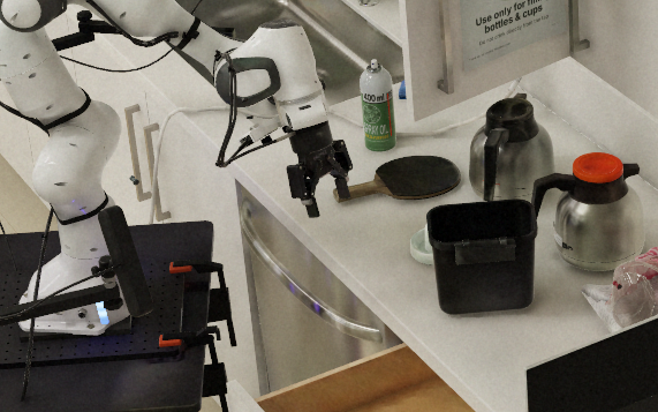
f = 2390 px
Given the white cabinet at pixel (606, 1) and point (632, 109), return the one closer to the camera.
The white cabinet at pixel (606, 1)
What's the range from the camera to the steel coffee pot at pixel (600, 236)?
4.27 m
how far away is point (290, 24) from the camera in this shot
4.12 m
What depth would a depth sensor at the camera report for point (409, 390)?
4.34 m
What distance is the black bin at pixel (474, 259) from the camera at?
4.14 m
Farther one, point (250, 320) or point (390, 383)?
Point (250, 320)
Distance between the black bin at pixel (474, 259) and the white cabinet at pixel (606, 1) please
0.54 m
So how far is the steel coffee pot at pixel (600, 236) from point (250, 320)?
0.98 m
